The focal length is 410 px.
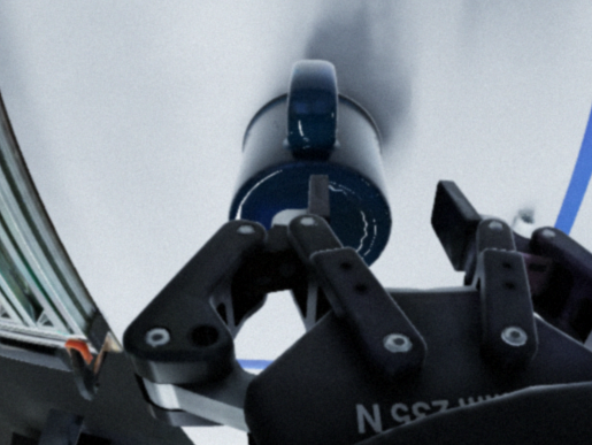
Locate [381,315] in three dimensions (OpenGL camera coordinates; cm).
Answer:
(1.7, -2.0, -8.2)

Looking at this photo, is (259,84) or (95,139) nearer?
(259,84)

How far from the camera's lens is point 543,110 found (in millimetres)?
266

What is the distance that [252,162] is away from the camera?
8.74 inches

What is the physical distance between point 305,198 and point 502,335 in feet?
0.50

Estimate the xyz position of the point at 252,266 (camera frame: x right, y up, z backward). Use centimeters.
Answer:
(-1.3, -1.3, -12.0)

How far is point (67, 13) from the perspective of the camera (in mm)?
236

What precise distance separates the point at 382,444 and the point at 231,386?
0.146 feet

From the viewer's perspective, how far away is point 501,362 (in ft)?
0.24

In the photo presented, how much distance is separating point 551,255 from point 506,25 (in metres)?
0.20

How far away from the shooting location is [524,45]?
0.23 meters

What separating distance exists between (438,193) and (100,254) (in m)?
0.35

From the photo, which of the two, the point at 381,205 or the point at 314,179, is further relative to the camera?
the point at 381,205

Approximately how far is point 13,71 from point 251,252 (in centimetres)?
29.6

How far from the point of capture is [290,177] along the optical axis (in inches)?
8.12

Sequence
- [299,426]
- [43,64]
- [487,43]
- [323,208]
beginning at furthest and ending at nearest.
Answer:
[43,64] → [487,43] → [323,208] → [299,426]

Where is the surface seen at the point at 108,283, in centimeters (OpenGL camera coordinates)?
(-20.6, -7.1, -41.6)

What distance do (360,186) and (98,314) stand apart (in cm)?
38.8

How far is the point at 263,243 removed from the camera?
0.391ft

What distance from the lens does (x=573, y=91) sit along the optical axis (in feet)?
0.83

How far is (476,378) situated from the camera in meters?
0.07

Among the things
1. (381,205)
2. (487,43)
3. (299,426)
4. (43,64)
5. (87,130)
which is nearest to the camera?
(299,426)

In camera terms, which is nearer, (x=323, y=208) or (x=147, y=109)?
(x=323, y=208)
